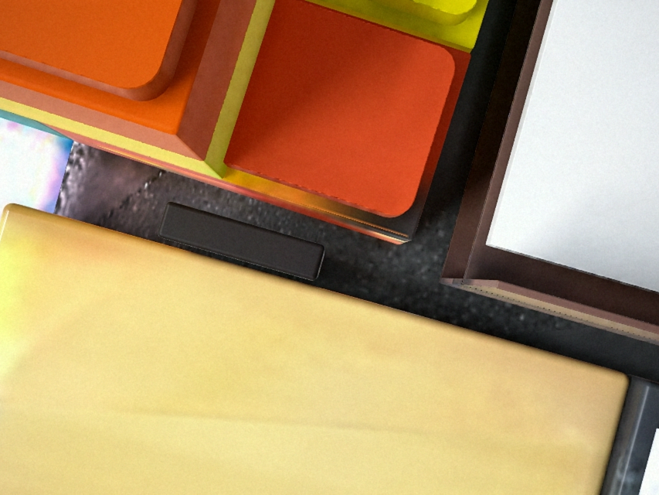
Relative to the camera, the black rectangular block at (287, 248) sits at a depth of thirteen inches.
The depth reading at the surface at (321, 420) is sixteen inches.
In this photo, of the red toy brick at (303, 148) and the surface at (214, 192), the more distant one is the surface at (214, 192).
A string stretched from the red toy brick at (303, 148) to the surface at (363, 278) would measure four inches.
